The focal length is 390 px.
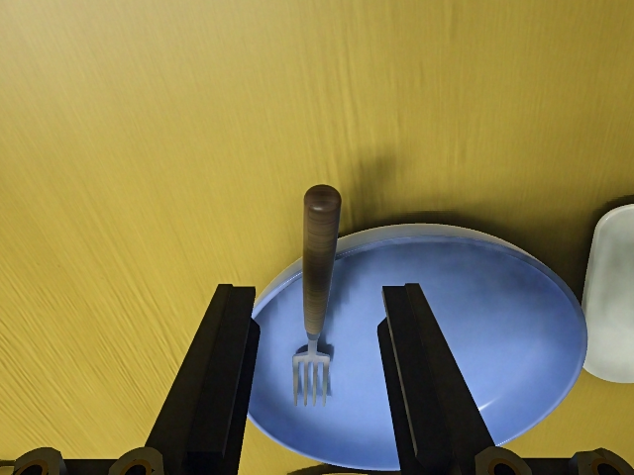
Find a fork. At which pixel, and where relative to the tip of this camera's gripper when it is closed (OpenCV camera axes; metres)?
(322, 216), offset (0.001, -0.032, 0.002)

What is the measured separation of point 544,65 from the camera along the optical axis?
170 millimetres

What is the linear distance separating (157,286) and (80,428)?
0.179m

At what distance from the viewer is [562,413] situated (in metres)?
0.309

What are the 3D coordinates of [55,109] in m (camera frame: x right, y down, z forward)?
(-0.121, -0.059, 0.179)

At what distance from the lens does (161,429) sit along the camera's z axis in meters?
0.085

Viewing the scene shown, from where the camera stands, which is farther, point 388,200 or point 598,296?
point 598,296

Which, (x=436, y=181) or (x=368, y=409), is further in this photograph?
(x=368, y=409)

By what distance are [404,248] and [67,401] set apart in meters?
0.281

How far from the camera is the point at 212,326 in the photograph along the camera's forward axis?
11.1cm

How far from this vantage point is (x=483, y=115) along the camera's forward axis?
0.596ft

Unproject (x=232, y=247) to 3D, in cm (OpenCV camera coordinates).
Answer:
(-4.9, 0.6, 22.2)

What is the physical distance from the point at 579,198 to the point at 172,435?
219 millimetres

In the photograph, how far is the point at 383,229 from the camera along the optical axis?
18.9 centimetres

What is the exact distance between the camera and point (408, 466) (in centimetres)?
9.6

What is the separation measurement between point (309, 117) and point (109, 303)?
0.565ft

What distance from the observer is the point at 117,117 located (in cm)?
18.2
